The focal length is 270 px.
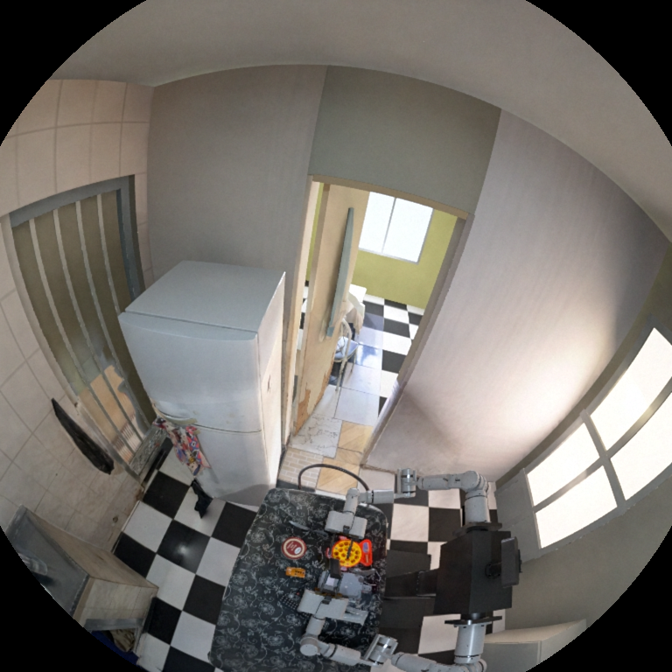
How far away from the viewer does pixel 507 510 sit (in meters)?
1.69

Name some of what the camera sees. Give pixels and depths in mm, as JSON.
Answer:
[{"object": "patterned cloth", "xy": [187, 444], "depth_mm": 1035}, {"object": "worn wooden door", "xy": [326, 281], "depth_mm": 1584}, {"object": "white refrigerator", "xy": [223, 358], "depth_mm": 784}, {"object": "chair", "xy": [347, 345], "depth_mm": 2394}]

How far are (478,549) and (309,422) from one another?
78.79 inches

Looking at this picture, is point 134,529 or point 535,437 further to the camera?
point 535,437

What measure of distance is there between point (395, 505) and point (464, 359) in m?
1.40

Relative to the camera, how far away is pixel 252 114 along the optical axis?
33.03 inches

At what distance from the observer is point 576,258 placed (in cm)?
90.3

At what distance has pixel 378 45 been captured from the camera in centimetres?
46.2

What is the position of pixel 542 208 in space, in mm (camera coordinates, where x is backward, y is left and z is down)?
(-839, -919, -568)

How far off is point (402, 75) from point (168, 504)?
293.3cm

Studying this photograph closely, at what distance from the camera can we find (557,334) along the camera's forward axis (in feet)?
3.76

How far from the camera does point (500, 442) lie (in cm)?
171.7

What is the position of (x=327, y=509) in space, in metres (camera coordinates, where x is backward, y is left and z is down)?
(-1.146, 0.042, 0.877)

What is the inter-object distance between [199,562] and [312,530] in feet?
3.56

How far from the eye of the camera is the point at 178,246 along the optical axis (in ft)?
4.15

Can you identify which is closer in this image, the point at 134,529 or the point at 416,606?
the point at 416,606

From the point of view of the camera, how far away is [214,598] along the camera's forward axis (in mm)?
1015

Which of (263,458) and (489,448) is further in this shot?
(489,448)
